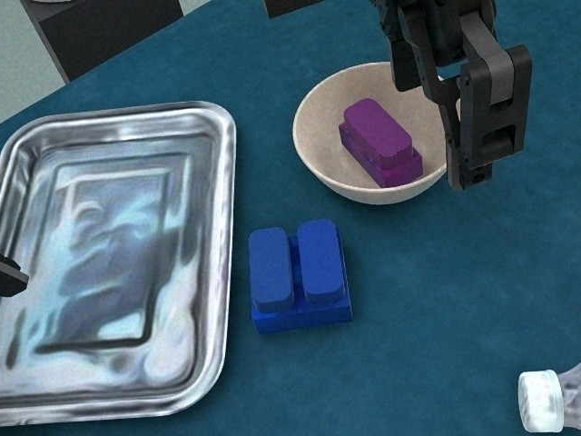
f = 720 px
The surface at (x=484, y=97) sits 27.6 cm from the camera.
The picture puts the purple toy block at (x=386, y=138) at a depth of 48.0 cm.
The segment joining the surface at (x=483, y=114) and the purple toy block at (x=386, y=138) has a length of 19.7 cm.
